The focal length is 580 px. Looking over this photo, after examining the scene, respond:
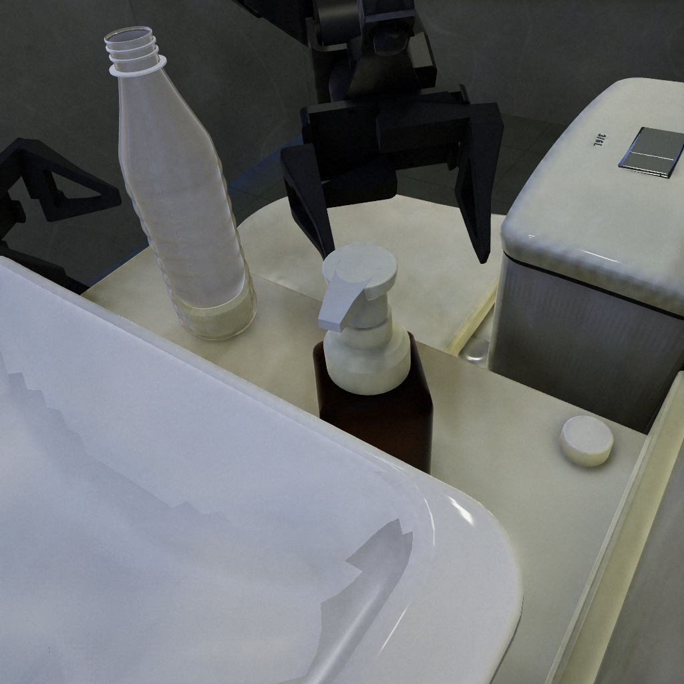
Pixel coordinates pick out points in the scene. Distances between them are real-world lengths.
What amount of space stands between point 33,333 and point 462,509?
28.2cm

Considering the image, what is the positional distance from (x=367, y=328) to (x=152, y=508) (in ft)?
0.547

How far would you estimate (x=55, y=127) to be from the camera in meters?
1.335

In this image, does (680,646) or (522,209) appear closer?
(680,646)

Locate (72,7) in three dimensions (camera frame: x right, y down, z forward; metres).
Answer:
(-0.588, -0.730, 1.271)

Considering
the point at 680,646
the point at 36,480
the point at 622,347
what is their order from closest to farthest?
the point at 680,646 < the point at 36,480 < the point at 622,347

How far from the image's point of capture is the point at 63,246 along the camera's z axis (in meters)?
1.462

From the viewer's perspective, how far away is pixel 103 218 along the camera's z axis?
152.5 centimetres

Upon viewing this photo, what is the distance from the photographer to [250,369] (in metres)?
0.448

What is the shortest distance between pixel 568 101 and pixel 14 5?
1553mm

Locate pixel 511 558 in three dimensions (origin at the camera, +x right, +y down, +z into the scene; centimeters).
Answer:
(5.5, 7.0, 18.9)

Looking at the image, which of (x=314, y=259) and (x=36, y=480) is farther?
(x=314, y=259)

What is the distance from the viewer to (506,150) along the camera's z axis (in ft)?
6.046

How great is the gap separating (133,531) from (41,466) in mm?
83

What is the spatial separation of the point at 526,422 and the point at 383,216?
613 mm

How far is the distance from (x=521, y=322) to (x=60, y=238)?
1.274 metres

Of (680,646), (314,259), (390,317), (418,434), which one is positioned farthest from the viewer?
(314,259)

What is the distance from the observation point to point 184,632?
27.9 cm

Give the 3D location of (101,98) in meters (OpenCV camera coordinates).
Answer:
(-0.578, -0.586, 1.402)

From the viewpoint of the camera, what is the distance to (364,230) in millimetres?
920

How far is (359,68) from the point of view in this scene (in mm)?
326

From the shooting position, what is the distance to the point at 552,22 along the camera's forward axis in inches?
68.89

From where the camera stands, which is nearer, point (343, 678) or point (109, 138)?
point (343, 678)
